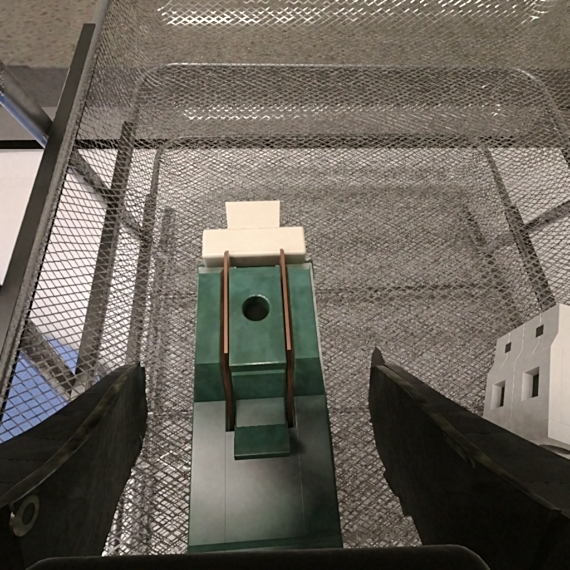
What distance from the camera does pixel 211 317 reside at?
100 mm

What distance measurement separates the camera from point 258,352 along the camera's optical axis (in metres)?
0.096

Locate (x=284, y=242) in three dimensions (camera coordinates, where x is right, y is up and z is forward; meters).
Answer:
(0.000, 0.013, 0.118)

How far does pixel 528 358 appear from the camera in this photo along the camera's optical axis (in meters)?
0.121

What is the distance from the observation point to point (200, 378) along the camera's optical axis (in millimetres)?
99

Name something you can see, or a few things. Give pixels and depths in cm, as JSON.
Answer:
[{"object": "silver mesh rack", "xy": [54, 142], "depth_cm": 14.1}]

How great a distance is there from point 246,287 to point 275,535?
0.063 m

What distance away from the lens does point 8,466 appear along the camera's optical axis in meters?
0.067

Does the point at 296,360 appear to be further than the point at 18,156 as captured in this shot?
No

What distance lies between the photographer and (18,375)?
0.286m

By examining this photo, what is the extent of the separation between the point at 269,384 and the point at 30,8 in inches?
16.53

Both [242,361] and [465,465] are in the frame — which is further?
[242,361]

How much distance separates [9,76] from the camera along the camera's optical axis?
122 mm

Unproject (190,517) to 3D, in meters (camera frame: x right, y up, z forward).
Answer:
(-0.024, -0.058, 0.096)

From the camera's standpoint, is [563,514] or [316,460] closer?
[563,514]

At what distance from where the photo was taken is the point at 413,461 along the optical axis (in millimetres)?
87

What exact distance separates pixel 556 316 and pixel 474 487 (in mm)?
76

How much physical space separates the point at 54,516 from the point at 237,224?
85mm
